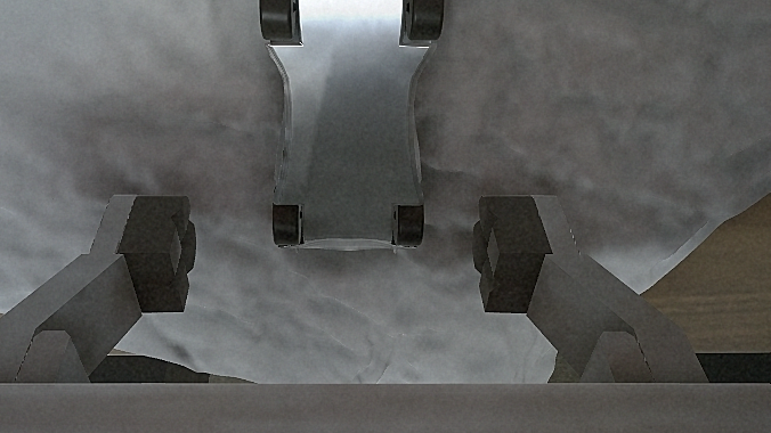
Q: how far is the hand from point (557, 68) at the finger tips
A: about 5.3 centimeters
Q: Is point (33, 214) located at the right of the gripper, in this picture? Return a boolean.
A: false
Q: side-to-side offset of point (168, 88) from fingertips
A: 3.2 centimeters left
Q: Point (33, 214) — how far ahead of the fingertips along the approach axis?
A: about 1.0 centimeters
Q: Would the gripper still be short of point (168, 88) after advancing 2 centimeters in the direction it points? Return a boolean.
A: false
